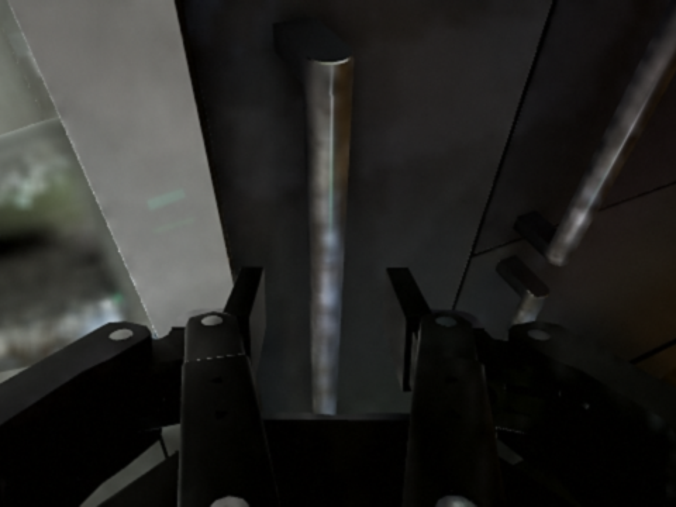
Depth of the spot at pixel (600,2) from the viewer? [cm]
Answer:
Close to 21.8cm.
Please report the distance between the lens and the spot at pixel (455,262). [cm]
Answer:
I'd estimate 31.7cm.
Farther one, the spot at pixel (189,210) or the spot at pixel (207,413)?
Answer:
The more distant is the spot at pixel (189,210).
How far away from the viewer does the spot at pixel (318,57) sit? [cm]
Answer:
Roughly 14.0cm from the viewpoint.
So how far away from us is the spot at pixel (142,375) in this picture? [cm]
Answer:
It's roughly 9.7cm from the lens.
